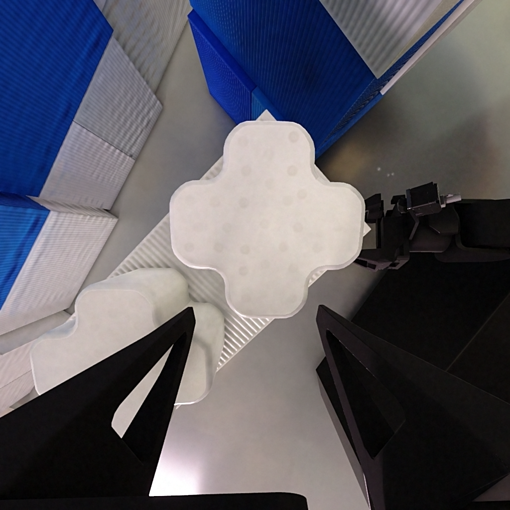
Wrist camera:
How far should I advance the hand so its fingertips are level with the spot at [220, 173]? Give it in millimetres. Roughly 35 millimetres ahead of the tips.
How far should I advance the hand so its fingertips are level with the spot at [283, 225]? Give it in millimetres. Roughly 24 millimetres ahead of the tips.
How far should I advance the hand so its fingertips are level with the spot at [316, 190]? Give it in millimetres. Roughly 31 millimetres ahead of the tips.
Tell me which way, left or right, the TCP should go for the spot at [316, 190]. Easy: right.
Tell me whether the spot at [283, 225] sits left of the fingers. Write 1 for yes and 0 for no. 0
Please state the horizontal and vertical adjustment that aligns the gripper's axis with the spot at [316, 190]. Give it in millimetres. You'd move 39 millimetres to the right and 74 millimetres up.
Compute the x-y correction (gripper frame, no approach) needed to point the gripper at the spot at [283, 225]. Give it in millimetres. Aligning the claw with the spot at [283, 225] in the gripper's frame takes 18 millimetres to the right and 53 millimetres up.
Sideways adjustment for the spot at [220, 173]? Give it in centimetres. About 2.2 centimetres to the left.
